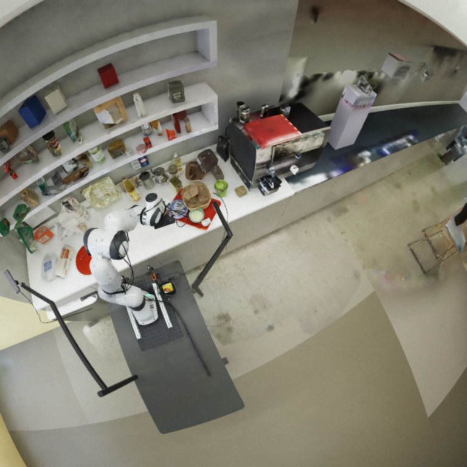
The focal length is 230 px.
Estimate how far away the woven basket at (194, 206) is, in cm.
174.1
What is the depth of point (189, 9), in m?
0.758
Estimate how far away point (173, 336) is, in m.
1.308
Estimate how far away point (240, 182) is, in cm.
180.1
